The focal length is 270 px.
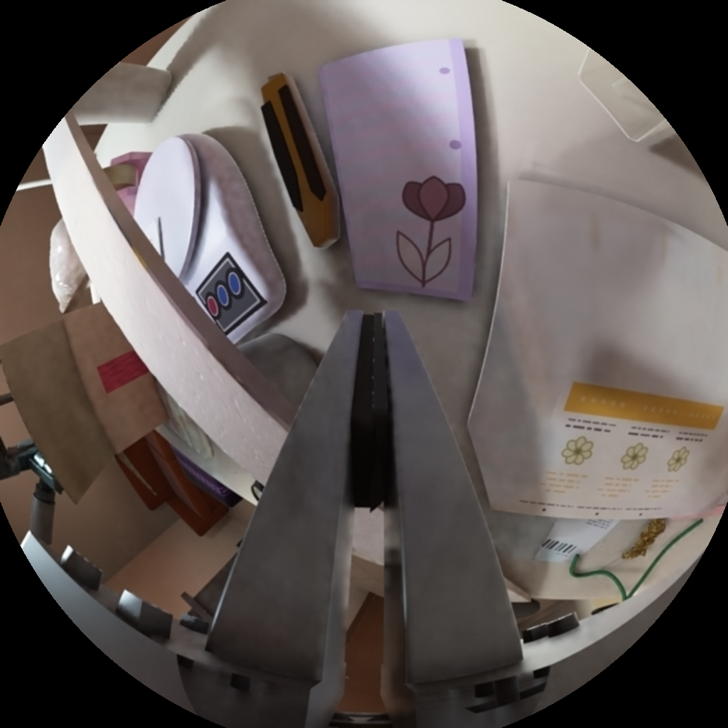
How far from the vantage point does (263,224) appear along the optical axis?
0.544 ft

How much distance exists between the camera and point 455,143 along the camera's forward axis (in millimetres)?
93

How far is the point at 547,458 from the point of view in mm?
130

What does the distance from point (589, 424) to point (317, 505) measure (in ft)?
0.526

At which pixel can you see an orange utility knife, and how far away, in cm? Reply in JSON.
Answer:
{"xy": [308, 168], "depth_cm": 12.1}

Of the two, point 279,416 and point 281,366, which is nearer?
point 279,416

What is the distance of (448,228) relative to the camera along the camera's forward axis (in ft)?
0.369

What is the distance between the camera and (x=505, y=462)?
14.3 cm

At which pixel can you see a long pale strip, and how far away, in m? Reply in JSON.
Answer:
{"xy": [129, 262], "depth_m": 0.075}

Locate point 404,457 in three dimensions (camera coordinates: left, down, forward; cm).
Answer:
(-0.4, 1.0, 2.7)

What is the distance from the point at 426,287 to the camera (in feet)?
0.424

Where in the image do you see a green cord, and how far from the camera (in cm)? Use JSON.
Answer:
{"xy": [571, 574], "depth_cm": 15.2}

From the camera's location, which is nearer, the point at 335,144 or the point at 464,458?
the point at 335,144

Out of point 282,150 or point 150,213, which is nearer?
point 282,150

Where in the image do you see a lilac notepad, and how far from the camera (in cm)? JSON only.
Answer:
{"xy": [389, 195], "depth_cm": 11.7}

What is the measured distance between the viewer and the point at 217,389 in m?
0.098

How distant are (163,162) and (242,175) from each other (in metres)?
0.091

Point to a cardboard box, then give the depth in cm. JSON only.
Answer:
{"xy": [70, 372], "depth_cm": 21.7}

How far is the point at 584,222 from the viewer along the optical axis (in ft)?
0.265

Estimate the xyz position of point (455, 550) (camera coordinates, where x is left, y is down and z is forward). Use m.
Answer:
(-0.007, 0.015, 0.017)

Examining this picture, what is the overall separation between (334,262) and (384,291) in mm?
37

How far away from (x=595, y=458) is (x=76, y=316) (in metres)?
0.588
